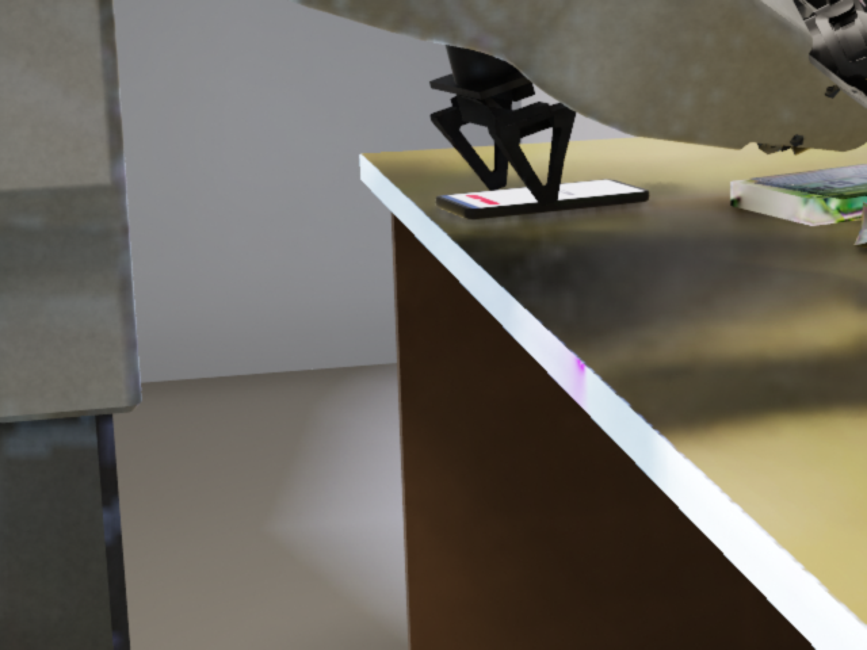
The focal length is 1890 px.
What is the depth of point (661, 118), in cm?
88.8
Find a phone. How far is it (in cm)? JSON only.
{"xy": [480, 209], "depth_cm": 145.5}
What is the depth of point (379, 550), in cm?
288.9
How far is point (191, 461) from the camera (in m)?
3.369
